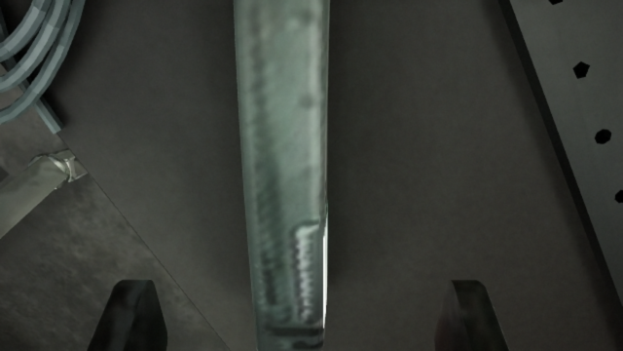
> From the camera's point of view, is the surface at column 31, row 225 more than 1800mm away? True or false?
False.
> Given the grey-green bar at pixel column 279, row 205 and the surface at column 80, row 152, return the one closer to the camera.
The grey-green bar at pixel column 279, row 205.
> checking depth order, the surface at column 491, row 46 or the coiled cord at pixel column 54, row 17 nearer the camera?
The coiled cord at pixel column 54, row 17.
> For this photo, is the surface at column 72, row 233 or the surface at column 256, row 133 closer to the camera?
The surface at column 256, row 133.
